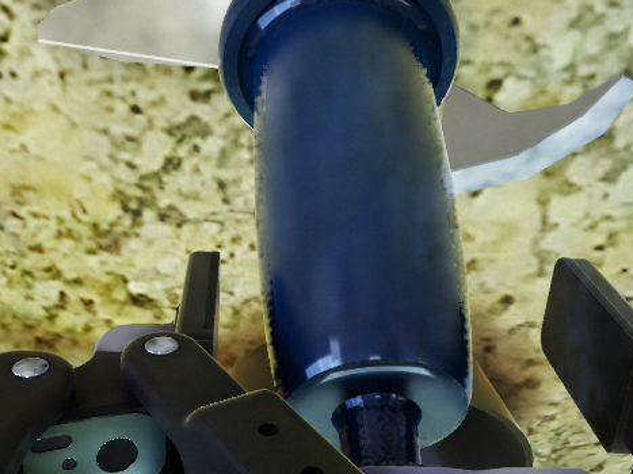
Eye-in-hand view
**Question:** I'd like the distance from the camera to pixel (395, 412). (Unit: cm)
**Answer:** ~13.4 cm

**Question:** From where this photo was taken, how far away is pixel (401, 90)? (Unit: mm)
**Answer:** ~175 mm

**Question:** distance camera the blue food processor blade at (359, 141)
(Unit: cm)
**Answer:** ~15.9 cm

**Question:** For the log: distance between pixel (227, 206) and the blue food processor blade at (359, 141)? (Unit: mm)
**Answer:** ~123 mm

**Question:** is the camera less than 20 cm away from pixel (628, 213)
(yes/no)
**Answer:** No

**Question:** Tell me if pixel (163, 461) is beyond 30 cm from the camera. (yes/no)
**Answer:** No

